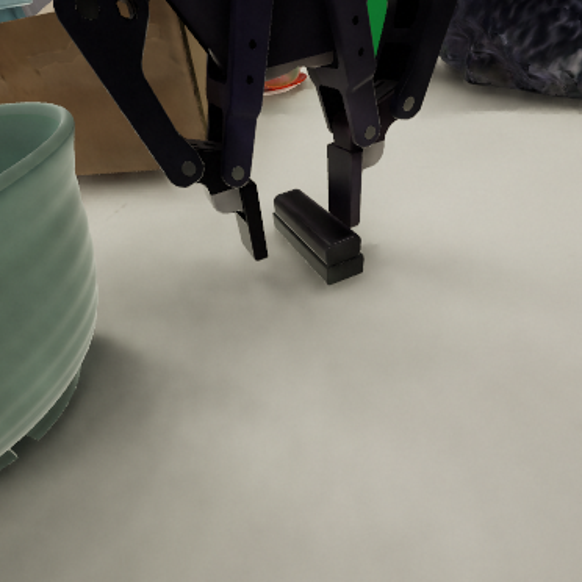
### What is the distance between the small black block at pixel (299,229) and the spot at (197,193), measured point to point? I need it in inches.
approximately 5.0 inches

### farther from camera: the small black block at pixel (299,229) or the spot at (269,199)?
the spot at (269,199)

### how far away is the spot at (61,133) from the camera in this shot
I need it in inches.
approximately 3.3 inches

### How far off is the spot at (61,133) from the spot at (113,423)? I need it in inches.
approximately 3.8 inches

